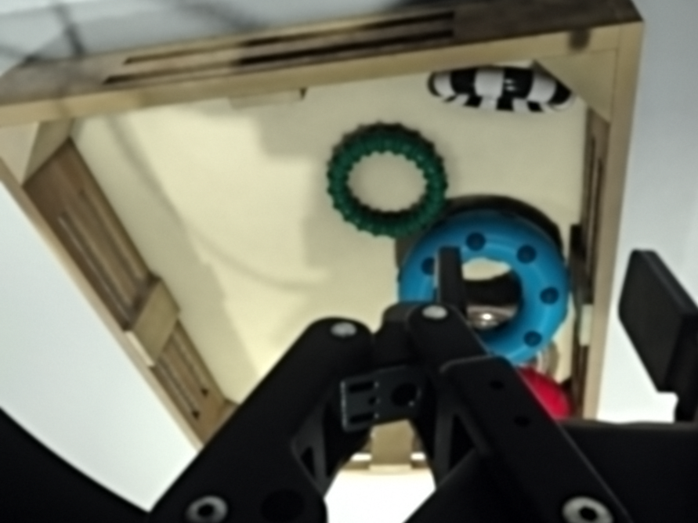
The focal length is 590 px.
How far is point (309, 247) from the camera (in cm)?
34.6
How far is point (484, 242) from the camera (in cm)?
30.2
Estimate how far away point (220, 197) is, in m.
0.326
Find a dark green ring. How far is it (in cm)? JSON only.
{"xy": [342, 164], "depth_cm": 29.3}
